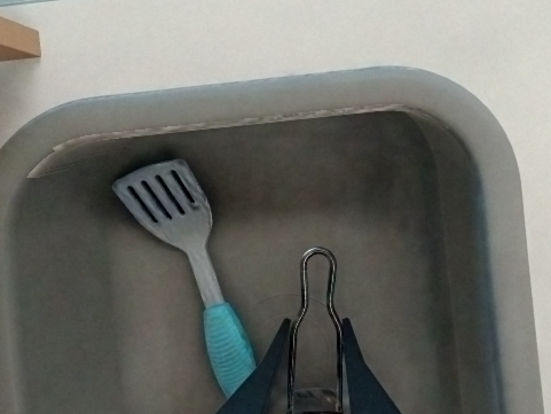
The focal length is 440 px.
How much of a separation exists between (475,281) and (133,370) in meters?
0.165

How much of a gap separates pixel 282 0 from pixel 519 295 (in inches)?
4.81

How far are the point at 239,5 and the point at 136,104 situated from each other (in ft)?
0.153

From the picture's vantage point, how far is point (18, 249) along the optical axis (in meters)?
0.166

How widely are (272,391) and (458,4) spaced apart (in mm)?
138

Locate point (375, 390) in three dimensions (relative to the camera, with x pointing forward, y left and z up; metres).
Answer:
(0.143, -0.032, -0.058)

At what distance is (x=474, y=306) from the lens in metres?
0.155

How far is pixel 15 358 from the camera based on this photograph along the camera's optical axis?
16.6 cm

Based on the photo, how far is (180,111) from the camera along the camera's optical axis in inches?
5.69

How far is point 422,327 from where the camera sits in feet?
0.694

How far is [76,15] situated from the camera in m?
0.151

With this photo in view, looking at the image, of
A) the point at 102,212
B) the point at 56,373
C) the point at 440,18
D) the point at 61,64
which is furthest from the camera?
the point at 102,212

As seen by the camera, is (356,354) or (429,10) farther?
(356,354)

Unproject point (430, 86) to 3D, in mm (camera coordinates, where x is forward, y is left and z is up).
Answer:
(130, -49, 38)

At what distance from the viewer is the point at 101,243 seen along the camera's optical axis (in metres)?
0.212

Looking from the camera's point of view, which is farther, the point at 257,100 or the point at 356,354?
the point at 356,354

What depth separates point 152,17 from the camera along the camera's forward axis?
0.147m

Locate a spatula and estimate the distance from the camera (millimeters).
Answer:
[219, 330], 219 millimeters
